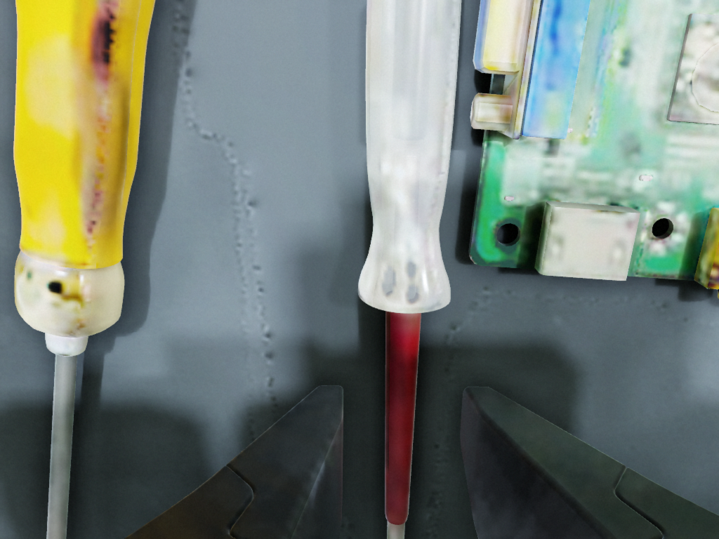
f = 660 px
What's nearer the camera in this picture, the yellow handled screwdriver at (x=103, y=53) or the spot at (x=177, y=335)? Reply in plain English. The yellow handled screwdriver at (x=103, y=53) is nearer.
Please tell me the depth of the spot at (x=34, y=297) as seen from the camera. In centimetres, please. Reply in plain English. About 9.9 cm from the camera.
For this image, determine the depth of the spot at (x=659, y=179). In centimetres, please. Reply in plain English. 10.8 cm or so.
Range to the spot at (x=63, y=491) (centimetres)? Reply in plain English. It's 11.9 cm away.
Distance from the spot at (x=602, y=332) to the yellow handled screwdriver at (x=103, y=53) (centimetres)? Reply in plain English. approx 9.3 cm
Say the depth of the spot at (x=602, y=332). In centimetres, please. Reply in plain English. 11.9 cm, roughly.
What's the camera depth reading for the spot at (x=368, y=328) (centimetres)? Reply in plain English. Around 11.8 cm.
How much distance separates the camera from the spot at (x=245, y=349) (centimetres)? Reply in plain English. Looks like 11.9 cm.
